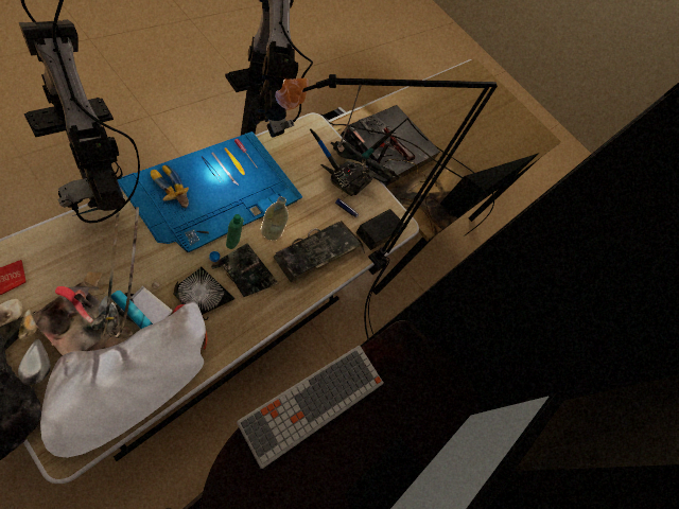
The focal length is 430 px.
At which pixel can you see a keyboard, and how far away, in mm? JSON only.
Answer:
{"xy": [334, 384], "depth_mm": 1205}

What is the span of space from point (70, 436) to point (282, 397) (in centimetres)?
48.4

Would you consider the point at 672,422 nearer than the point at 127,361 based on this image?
No

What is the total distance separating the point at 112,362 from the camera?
3.046 ft

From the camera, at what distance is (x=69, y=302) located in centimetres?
97.8

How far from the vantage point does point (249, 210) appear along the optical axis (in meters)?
1.289

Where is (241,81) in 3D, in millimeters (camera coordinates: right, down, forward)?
(-343, -606, 1499)

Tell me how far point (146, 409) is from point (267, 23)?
3.610 ft

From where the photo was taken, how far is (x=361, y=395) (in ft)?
3.981

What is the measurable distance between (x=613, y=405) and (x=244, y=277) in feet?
4.586

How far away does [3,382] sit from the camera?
0.892 meters

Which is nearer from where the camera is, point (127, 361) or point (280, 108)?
point (127, 361)

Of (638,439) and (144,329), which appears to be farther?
(638,439)

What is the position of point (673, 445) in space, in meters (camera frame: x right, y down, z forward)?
(0.911, 0.523, 1.171)

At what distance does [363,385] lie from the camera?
1.235m

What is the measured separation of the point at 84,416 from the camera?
87.1cm

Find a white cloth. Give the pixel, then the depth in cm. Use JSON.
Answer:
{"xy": [127, 374], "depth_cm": 92.2}

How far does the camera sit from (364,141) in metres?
1.541

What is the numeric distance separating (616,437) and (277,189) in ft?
4.431

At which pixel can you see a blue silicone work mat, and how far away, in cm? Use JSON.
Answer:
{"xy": [211, 196], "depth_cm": 127.7}

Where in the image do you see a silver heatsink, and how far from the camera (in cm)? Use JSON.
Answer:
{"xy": [206, 298], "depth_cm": 111.2}
